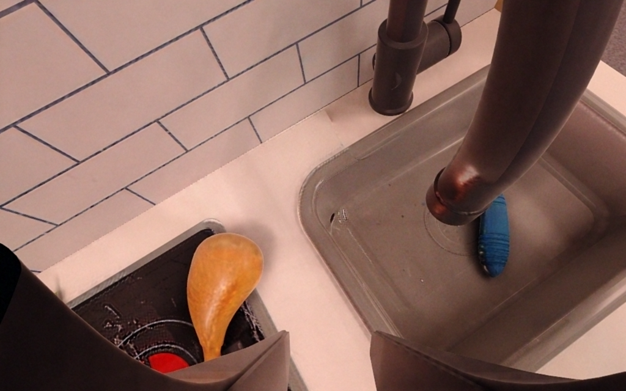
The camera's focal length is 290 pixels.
### left or right for the spoon
right

### Please estimate how far the spoon lies ahead of the gripper tips along its pointing axis. Measure in centimetres.
12.7

### Which of the tap lever and the drumstick is closer to the fingertips of the robot arm?
drumstick

